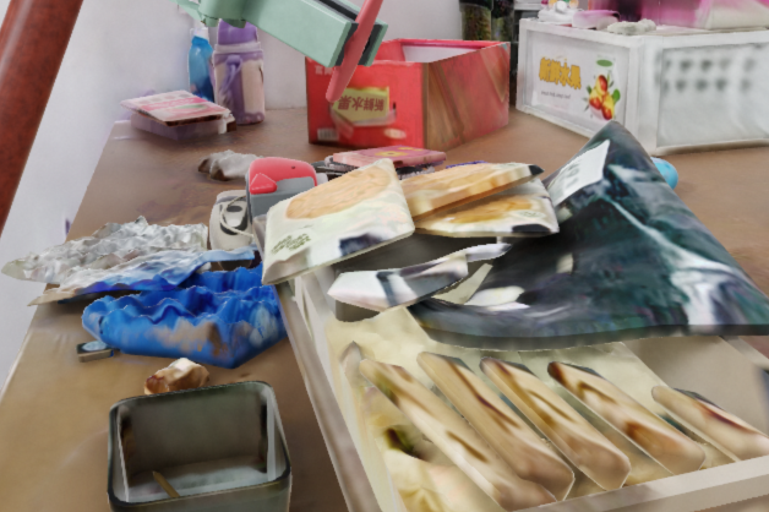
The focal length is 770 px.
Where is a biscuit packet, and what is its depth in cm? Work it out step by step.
Position in the image: (312, 216)
Edge pixels: (264, 245), (403, 194)
Size in pixels = sqrt((403 - 264)^2 + (245 - 194)^2) = 148 px
Physical size: about 8.7 cm
Depth = focal length * physical size / size in pixels = 770 * 8.7 / 148 = 45.3 cm
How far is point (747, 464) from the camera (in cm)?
26.2
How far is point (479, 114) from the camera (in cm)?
110.7
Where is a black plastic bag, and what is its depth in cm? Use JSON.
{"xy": [652, 263], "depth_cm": 38.1}
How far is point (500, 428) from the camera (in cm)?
29.7
